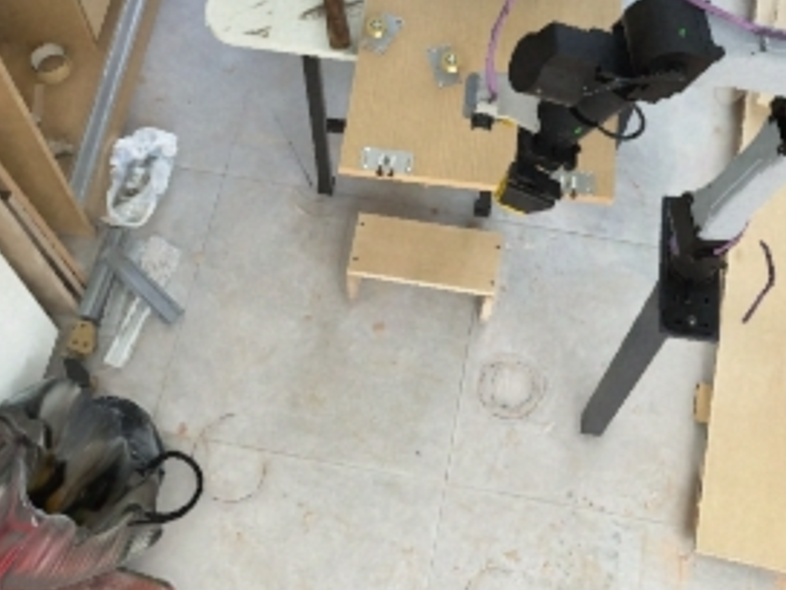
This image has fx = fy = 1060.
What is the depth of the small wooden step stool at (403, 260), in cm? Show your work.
Actual size ≈ 30.1 cm
Edges: (350, 251), (496, 277)
Size in the image = √((496 - 350)² + (277 - 251)²) = 148 px
Depth = focal length · actual size / size in the image = 1060 · 30.1 / 148 = 215.6 cm
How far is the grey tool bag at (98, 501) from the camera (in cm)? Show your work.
Actual size ≈ 31.9 cm
Edges: (95, 399), (101, 572)
Size in the image = √((101 - 95)² + (572 - 399)²) = 173 px
Depth = focal length · actual size / size in the image = 1060 · 31.9 / 173 = 195.5 cm
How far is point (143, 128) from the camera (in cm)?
235.1
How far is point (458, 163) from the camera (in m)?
1.506
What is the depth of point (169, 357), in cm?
218.8
